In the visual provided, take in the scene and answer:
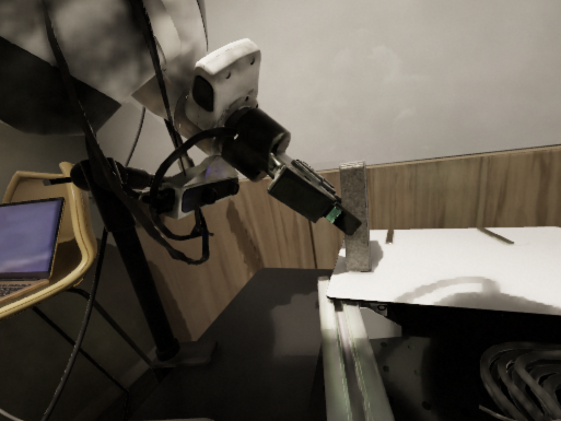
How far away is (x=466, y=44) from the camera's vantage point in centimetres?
39.8

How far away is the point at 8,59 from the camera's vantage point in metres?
0.136

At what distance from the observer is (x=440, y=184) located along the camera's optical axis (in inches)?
19.24

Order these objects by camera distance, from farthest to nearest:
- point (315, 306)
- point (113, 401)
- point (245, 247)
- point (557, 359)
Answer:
point (113, 401) → point (245, 247) → point (315, 306) → point (557, 359)

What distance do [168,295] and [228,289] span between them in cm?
40.2

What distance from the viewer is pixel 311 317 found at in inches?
10.89

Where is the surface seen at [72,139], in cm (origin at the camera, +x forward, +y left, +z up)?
(97.3, 82.5, 28.8)

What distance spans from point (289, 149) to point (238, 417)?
0.573 metres

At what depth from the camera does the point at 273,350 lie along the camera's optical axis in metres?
0.242

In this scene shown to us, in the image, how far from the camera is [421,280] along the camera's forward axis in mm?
213

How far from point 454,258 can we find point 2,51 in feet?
1.318

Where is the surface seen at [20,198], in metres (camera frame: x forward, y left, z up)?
(0.767, 0.798, 0.038)

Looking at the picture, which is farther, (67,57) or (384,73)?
(384,73)

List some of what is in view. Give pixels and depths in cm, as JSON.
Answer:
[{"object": "white board", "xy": [450, 277], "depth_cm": 20.9}, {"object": "laptop", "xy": [18, 242], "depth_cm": 61.5}, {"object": "grey rectangular block", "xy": [355, 255], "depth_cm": 24.2}]

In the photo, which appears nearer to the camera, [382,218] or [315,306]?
[315,306]

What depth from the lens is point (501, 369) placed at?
0.148 meters

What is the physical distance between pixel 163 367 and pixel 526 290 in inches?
14.73

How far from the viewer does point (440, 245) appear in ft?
0.912
